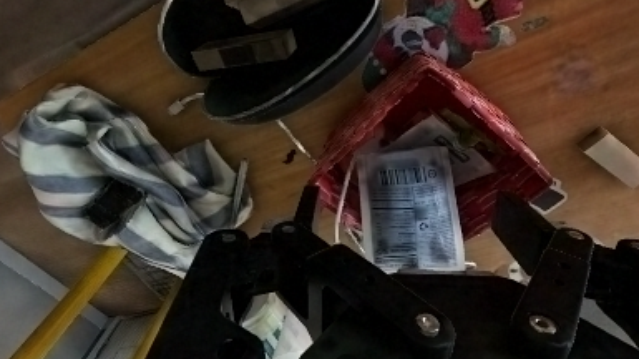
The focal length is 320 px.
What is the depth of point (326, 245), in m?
0.102
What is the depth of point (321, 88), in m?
0.219
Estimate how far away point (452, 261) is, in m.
0.267
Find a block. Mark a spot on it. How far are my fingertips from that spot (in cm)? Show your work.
Where the fingertips would meet: pixel (403, 194), depth ≈ 17.1 cm
Block: pixel (216, 52), depth ≈ 23.9 cm
Forward = object depth − fingertip depth = 23.9 − 17.1 = 6.8 cm
Right of the fingertips ≈ -12.6 cm
Down from the fingertips ≈ -10.0 cm
Total distance = √(forward² + right² + down²) = √(6.8² + (-12.6)² + (-10.0)²) = 17.5 cm
